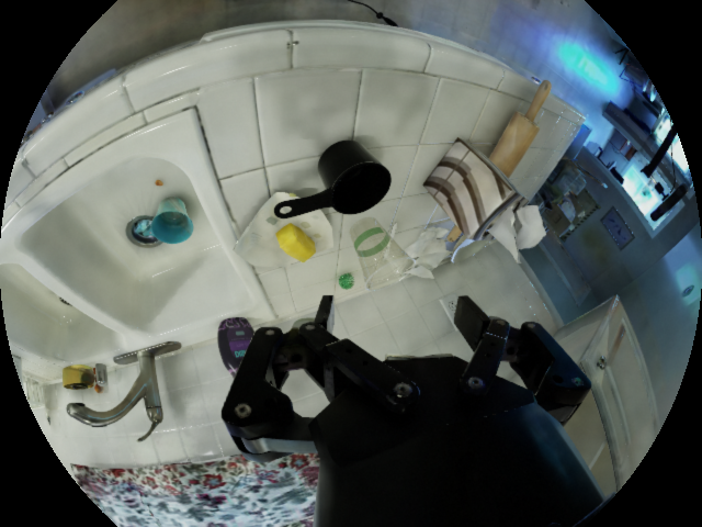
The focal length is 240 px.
Q: Work out how far the crumpled white napkin located at (420, 248) is from the black measuring cup located at (364, 187). Give it in centimetres.
A: 35.0 cm
Q: Say whether the spot at pixel (489, 474) is located less than 1 cm from the camera that shot this. Return a boolean.
A: false
Q: Give me the depth of the crumpled white napkin located at (420, 248). Give it in centimetres.
A: 61.5 cm
Q: Is the gap between the camera and the yellow butter located at (296, 247) smaller than 70 cm? Return a boolean.
A: true
Q: How far off is the yellow butter located at (296, 247) from the spot at pixel (416, 369)? Give it in centimetres.
A: 29.7 cm
